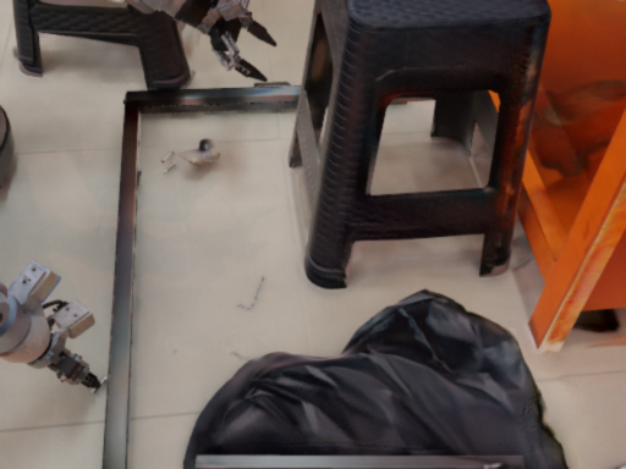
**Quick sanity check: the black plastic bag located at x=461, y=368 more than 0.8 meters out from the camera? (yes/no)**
yes

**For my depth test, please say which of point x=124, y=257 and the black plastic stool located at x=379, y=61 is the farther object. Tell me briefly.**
That's point x=124, y=257.

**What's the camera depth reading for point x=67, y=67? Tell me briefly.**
Around 1.69 meters.

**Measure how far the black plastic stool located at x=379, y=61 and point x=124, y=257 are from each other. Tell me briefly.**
They're about 0.57 meters apart.

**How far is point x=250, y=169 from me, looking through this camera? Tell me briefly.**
Estimated at 1.50 meters.

